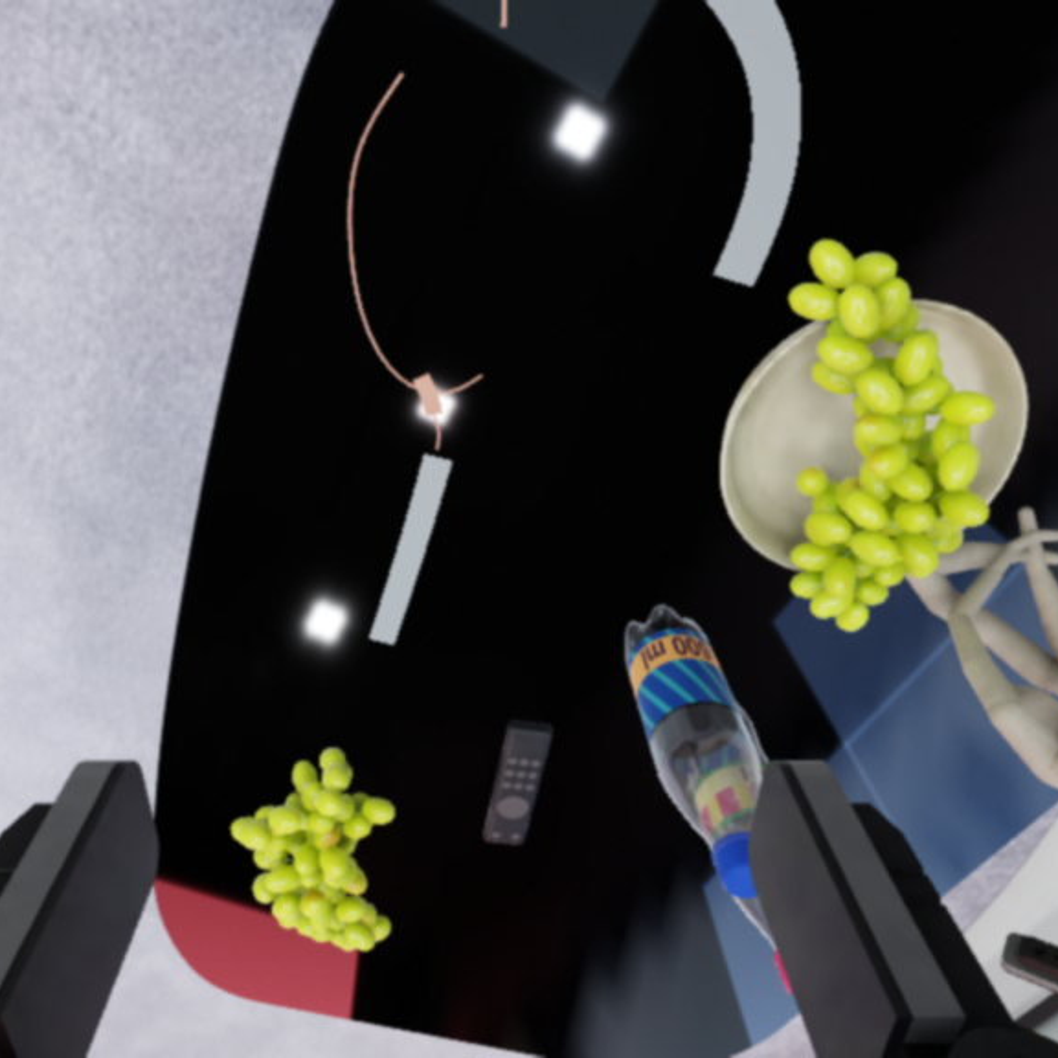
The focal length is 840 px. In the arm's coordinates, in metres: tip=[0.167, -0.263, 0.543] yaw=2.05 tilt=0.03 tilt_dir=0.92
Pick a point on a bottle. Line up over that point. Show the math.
Bottle: pixel (684, 730)
Where the gripper would land: (452, 233)
Offset right in the image ≈ 0.143 m
Offset up in the image ≈ -0.274 m
Image right, in the arm's axes = (cos(yaw), sin(yaw)) = (cos(2.05), sin(2.05)) = (-0.461, 0.887)
Image up, in the arm's axes = (-sin(yaw), cos(yaw)) = (-0.887, -0.461)
Move = offset right · image right + offset up · image up = 0.143 · (-0.461, 0.887) + (-0.274) · (-0.887, -0.461) = (0.177, 0.253) m
New position = tip + move = (0.167, -0.263) + (0.177, 0.253) = (0.344, -0.010) m
Distance to move = √(0.177² + 0.253²) = 0.309 m
Already lined up (within 0.02 m)? 0.309 ≥ 0.02, so no
